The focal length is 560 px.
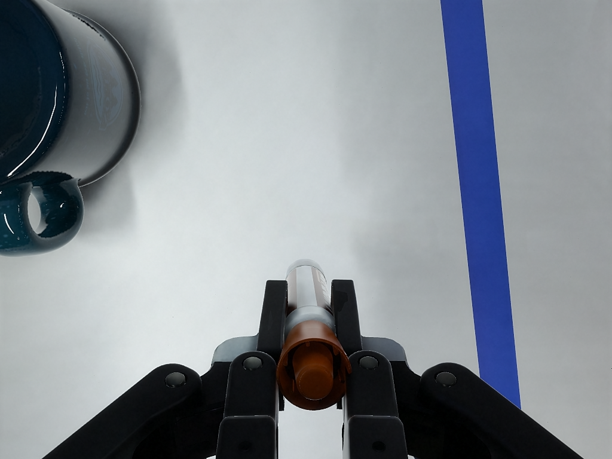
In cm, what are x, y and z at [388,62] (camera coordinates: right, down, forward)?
(4.8, -9.8, 33.0)

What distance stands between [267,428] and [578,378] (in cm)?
30.2

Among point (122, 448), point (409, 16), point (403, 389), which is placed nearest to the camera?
point (122, 448)

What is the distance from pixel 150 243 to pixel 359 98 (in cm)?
15.3

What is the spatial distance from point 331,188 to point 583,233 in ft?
0.511

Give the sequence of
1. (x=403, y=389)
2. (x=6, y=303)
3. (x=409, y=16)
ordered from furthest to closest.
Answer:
(x=6, y=303), (x=409, y=16), (x=403, y=389)

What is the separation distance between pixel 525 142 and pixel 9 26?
0.277m

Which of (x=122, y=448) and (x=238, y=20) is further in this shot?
(x=238, y=20)

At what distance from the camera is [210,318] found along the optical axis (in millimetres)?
350

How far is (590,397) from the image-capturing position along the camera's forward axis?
35.7 cm

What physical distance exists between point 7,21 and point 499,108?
26.0cm

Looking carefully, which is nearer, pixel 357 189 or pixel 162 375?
pixel 162 375

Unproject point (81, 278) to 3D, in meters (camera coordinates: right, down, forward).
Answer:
(-0.138, 0.030, 0.347)

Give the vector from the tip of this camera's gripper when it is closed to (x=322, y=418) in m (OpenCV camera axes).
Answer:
(0.009, 0.095, 0.171)

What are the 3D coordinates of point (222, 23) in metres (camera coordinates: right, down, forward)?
(-0.048, -0.120, 0.327)

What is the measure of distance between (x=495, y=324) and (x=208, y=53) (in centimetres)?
24.0

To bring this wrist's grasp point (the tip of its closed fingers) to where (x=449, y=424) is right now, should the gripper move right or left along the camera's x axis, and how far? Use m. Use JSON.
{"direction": "right", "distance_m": 0.034}

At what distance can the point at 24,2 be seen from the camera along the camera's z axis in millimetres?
236

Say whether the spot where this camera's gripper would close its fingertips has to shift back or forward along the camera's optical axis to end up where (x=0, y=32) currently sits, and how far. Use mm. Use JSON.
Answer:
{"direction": "forward", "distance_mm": 53}

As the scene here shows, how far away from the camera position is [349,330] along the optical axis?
15.8 centimetres

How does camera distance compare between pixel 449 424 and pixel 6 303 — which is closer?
pixel 449 424

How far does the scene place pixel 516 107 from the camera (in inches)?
13.13

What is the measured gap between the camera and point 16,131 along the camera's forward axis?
0.246 m

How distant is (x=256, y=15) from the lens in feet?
1.071

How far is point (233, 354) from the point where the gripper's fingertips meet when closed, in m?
0.041

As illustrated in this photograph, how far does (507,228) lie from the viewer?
0.343m

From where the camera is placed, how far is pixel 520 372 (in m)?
0.355
